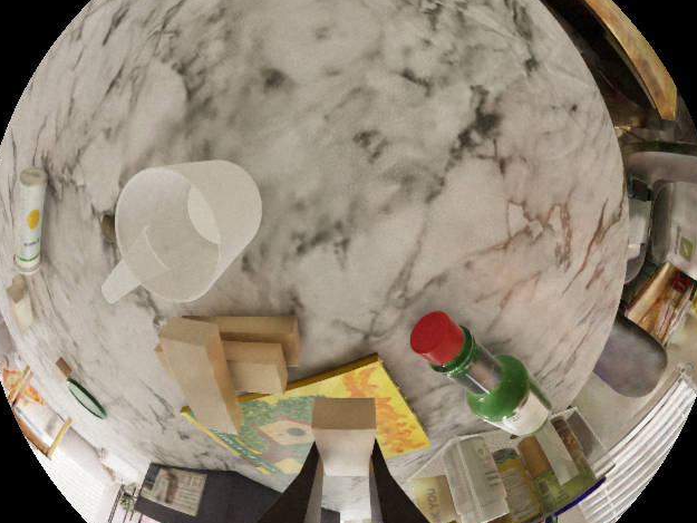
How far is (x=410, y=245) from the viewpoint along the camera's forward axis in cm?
12.1

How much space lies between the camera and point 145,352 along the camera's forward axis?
0.487ft

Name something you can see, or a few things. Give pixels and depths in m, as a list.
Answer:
- wooden block [347, 442]: 0.087 m
- green bottle [495, 389]: 0.119 m
- translucent plastic scoop [165, 207]: 0.093 m
- transparent box [497, 491]: 0.136 m

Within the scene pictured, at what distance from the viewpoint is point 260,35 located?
77mm

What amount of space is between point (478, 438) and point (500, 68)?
309 millimetres

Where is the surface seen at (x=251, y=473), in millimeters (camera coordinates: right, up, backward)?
(-132, -284, -242)

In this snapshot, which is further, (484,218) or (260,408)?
(260,408)

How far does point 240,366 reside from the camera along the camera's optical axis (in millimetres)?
110

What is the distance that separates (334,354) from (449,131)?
0.136 metres

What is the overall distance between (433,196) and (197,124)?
11.6cm

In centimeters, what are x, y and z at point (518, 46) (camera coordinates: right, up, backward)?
(8.8, 11.2, -7.7)

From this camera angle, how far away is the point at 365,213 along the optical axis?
0.114 metres

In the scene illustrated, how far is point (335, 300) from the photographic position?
13.2cm

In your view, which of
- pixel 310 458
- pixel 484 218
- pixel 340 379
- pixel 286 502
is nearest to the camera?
pixel 286 502

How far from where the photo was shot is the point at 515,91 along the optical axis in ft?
0.292

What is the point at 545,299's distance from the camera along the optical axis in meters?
0.140

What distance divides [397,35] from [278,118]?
66 millimetres
